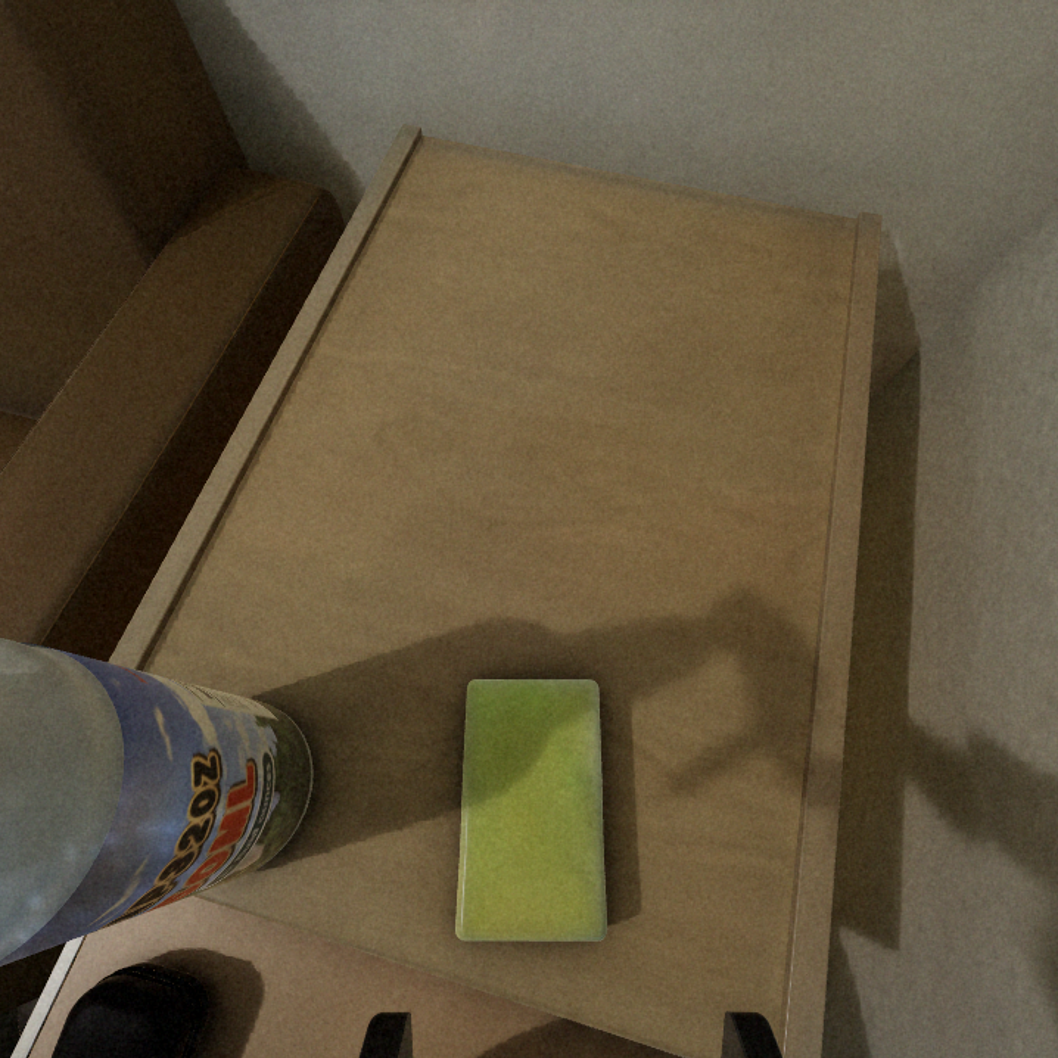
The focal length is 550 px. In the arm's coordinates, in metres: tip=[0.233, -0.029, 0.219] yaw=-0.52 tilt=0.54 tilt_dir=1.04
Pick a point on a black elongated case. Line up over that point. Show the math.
Black elongated case: pixel (146, 1023)
Going straight down, the gripper lands at: (546, 879)
Gap right in the image ≈ -0.181 m
Gap up in the image ≈ -0.062 m
Image right, in the arm's axes = (cos(yaw), sin(yaw)) = (cos(-0.52), sin(-0.52)) = (0.868, -0.497)
Image up, in the arm's axes = (-sin(yaw), cos(yaw)) = (0.497, 0.868)
Move = gap right * image right + gap up * image up = -0.181 * (0.868, -0.497) + (-0.062) * (0.497, 0.868) = (-0.188, 0.036) m
Target = tip + move = (0.233, -0.029) + (-0.188, 0.036) = (0.045, 0.007) m
Length of the move = sqrt((-0.188)^2 + 0.036^2) = 0.191 m
Lined up already (within 0.02 m)? 0.191 >= 0.02, so no
